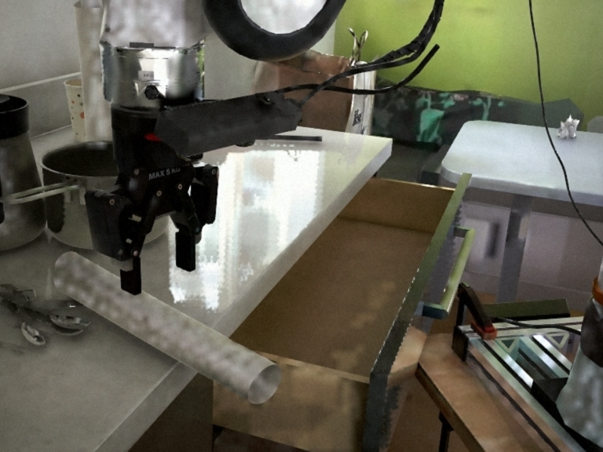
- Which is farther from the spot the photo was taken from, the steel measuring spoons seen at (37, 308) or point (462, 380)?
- point (462, 380)
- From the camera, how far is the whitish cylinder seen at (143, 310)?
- 0.681 meters
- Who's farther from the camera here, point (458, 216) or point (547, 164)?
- point (547, 164)
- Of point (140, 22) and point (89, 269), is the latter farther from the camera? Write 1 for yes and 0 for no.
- 1
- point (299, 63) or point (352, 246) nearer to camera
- point (352, 246)
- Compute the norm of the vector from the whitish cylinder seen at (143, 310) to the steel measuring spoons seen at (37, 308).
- 0.131 meters
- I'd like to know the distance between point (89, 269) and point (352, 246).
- 0.747 meters
